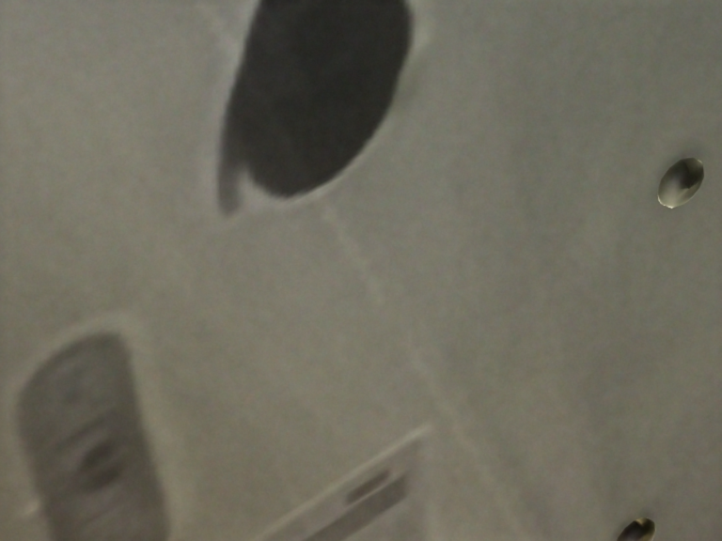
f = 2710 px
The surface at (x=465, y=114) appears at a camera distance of 41.0 cm.
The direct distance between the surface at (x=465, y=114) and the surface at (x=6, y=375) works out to 8.3 cm.
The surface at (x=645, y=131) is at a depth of 44.6 cm.
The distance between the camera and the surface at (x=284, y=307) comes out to 41.0 cm.
